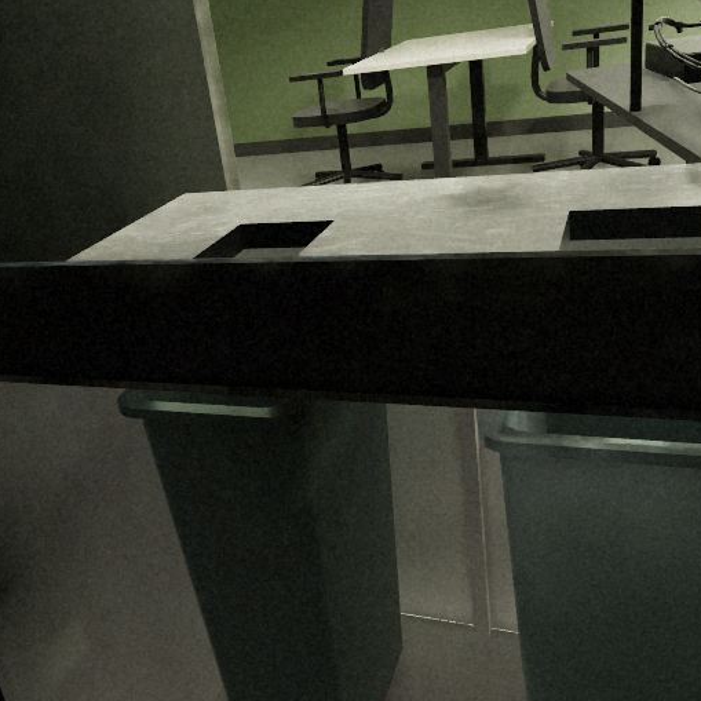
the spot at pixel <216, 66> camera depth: 1.391 m
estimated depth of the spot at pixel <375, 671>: 1.161 m
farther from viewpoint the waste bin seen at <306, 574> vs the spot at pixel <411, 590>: the spot at pixel <411, 590>
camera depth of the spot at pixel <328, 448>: 0.916 m
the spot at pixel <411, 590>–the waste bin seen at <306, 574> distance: 0.533 m
